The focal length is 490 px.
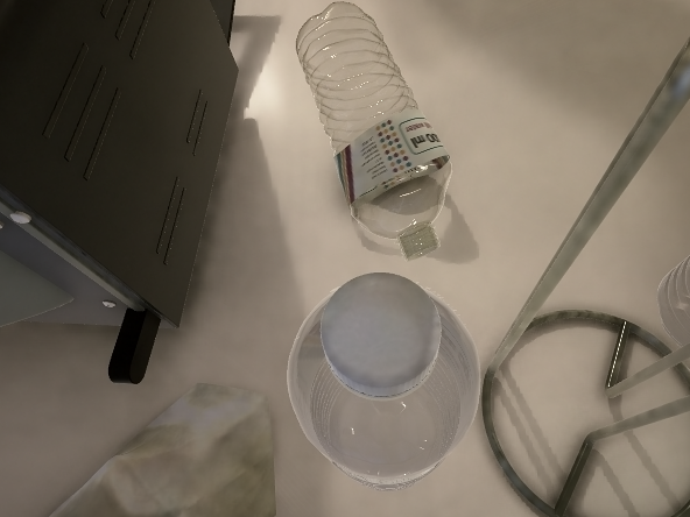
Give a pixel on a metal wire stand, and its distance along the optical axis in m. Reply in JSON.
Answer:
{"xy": [604, 192], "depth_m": 0.126}

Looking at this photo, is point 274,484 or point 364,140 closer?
point 274,484

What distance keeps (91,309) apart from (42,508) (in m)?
0.122

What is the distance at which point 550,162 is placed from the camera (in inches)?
14.45

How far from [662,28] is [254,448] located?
467 mm

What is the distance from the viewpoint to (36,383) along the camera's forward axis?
323 millimetres

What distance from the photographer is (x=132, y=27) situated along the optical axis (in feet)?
0.789

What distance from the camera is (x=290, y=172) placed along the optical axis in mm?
383

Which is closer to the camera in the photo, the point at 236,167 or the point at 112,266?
the point at 112,266

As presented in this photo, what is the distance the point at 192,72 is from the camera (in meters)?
0.312

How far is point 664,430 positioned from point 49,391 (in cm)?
37.7

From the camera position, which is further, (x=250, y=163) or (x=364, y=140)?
(x=250, y=163)

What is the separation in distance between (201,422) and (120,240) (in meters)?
0.122

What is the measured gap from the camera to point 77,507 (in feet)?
0.828

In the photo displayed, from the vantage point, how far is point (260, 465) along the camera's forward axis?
28.7 cm

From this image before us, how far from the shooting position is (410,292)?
4.79 inches

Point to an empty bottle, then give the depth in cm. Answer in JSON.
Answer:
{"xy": [392, 162], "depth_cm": 32.9}

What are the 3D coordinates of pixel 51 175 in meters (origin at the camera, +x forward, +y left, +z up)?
(0.188, 0.114, 0.032)

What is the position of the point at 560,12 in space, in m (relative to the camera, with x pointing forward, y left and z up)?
(0.439, -0.193, 0.221)
